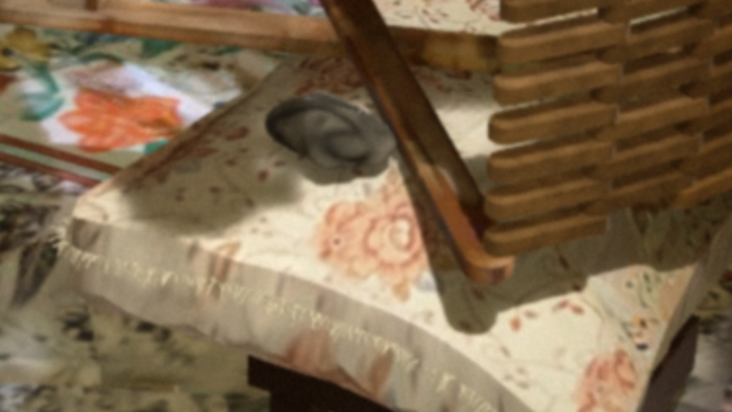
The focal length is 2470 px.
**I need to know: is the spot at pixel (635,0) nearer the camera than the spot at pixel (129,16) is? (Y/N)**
Y.

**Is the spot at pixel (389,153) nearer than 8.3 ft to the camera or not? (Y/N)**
Y.

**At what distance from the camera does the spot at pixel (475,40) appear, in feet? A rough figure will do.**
6

